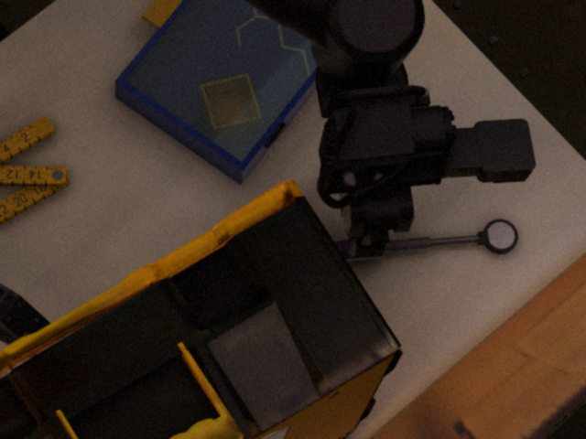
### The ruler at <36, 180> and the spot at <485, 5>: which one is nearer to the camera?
ruler at <36, 180>

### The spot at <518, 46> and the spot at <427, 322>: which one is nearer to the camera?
spot at <427, 322>

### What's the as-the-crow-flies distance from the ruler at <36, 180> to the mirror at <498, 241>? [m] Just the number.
0.42

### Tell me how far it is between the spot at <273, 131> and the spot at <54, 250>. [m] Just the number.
0.22

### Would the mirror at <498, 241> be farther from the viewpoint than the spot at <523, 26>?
No.

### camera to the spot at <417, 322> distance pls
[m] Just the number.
2.05

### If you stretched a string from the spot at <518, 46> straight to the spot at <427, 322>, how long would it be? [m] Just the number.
0.86

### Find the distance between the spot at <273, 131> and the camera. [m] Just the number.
2.06

